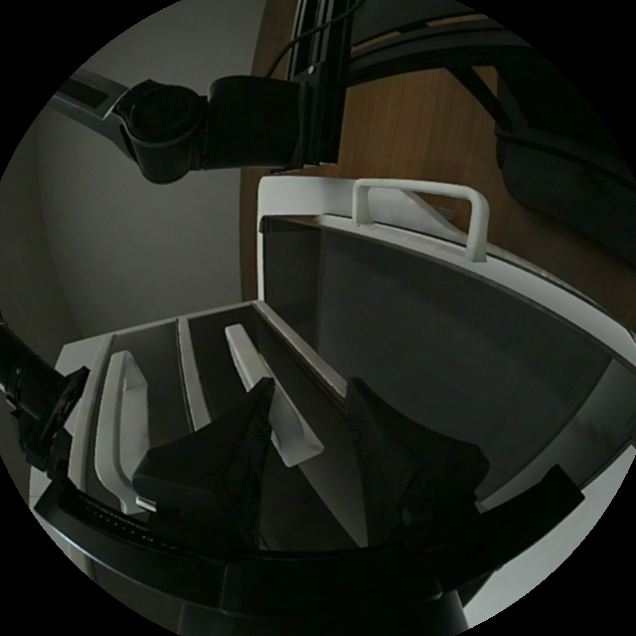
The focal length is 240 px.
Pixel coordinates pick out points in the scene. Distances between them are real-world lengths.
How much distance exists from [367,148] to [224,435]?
1382 millimetres

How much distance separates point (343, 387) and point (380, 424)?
0.291 ft

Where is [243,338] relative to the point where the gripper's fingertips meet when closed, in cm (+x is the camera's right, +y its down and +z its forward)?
(-4.2, -2.2, 3.5)

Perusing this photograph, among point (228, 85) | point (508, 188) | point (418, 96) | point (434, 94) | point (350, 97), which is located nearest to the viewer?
point (228, 85)

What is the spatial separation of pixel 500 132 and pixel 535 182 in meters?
0.157

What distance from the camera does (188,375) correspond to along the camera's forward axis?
0.152m

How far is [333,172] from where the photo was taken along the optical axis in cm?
131.4

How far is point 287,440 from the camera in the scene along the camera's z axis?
9.1 cm

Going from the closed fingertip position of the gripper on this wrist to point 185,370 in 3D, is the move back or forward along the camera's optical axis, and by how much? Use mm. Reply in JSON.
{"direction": "forward", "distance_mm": 49}

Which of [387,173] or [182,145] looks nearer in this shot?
[182,145]

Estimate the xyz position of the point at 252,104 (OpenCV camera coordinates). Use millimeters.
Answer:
(-56, -182, 141)

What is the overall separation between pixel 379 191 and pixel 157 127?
0.201 meters

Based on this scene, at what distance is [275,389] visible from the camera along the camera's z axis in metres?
0.106

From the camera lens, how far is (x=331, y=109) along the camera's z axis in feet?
0.581

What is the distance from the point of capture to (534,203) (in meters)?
0.386

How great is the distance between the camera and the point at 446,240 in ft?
0.491

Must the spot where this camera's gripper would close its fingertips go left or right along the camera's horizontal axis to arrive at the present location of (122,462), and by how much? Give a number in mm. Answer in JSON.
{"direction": "left", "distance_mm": 102}

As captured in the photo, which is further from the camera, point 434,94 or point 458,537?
point 434,94

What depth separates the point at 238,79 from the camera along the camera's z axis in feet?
0.398

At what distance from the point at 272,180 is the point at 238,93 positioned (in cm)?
27.9

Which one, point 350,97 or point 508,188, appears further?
point 350,97

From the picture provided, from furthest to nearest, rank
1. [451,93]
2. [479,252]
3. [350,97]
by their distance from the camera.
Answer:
1. [350,97]
2. [451,93]
3. [479,252]

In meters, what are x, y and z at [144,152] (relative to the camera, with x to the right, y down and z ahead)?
(-0.134, -0.128, 0.118)

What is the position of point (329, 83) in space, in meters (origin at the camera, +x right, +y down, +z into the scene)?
(0.011, -0.230, 0.154)

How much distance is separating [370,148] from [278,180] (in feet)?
3.181

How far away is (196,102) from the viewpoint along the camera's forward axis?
0.109 metres

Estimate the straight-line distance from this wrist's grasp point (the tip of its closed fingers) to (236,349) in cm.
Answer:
5.3
